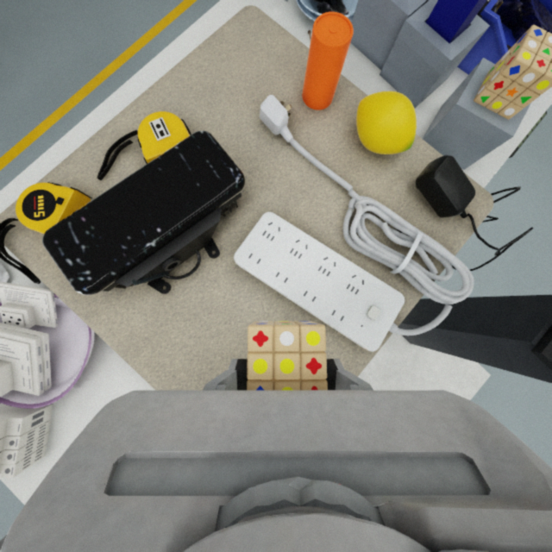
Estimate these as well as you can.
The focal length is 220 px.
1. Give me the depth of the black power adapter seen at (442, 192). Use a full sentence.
From the viewpoint of this photo, the black power adapter seen at (442, 192) is 296 mm away.
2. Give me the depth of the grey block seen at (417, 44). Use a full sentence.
From the viewpoint of this photo, the grey block seen at (417, 44) is 343 mm away.
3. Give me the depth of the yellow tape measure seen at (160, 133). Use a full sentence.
From the viewpoint of this photo, the yellow tape measure seen at (160, 133) is 297 mm away.
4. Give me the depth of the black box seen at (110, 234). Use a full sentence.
From the viewpoint of this photo, the black box seen at (110, 234) is 251 mm away.
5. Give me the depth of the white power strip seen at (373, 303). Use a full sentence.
From the viewpoint of this photo, the white power strip seen at (373, 303) is 283 mm away.
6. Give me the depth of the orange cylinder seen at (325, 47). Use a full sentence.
From the viewpoint of this photo, the orange cylinder seen at (325, 47) is 263 mm away.
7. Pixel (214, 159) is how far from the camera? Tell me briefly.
Pixel (214, 159) appears at a camera distance of 266 mm.
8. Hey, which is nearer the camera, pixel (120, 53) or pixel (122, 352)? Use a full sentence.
Checking pixel (120, 53) against pixel (122, 352), the one with less depth is pixel (122, 352).
